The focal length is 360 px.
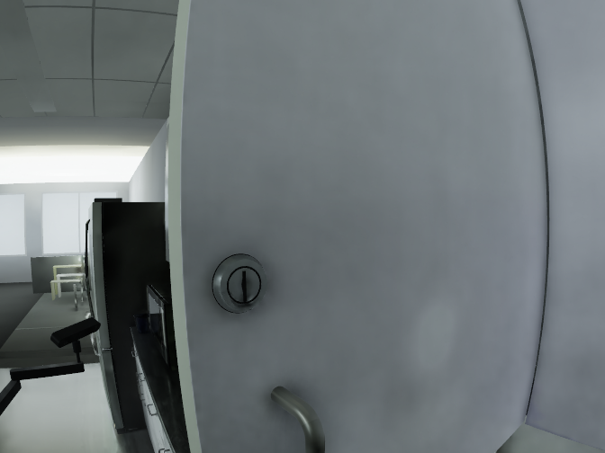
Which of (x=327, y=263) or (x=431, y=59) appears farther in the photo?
(x=431, y=59)

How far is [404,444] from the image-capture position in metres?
0.202

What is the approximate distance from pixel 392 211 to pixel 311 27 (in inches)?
4.04

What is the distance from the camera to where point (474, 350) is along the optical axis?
249 mm

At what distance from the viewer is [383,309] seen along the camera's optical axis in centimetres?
18.5

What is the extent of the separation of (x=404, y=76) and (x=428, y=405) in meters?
0.211

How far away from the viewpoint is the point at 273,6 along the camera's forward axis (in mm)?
145

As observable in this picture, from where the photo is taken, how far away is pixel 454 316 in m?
0.227

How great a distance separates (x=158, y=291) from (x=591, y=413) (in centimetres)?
193.2

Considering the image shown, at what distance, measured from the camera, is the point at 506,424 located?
313 millimetres

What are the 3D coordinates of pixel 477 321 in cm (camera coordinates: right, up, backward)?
(13.4, -7.1, -24.9)

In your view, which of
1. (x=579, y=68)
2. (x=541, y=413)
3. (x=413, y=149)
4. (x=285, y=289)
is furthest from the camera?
(x=541, y=413)

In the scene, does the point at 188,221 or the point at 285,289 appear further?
the point at 285,289

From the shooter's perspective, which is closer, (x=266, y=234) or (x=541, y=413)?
(x=266, y=234)

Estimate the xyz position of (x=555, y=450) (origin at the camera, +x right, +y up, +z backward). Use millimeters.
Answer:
(544, -469, -536)

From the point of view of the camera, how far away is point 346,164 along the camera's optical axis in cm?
16.9

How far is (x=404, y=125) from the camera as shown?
19.5cm

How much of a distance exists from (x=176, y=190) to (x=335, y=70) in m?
0.096

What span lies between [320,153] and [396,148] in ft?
0.176

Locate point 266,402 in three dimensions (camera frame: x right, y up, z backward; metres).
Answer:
(-0.015, -0.076, -0.144)

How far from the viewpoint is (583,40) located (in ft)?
0.928

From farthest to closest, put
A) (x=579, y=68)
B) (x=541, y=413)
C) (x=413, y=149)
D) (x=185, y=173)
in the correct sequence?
(x=541, y=413)
(x=579, y=68)
(x=413, y=149)
(x=185, y=173)

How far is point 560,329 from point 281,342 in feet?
1.160
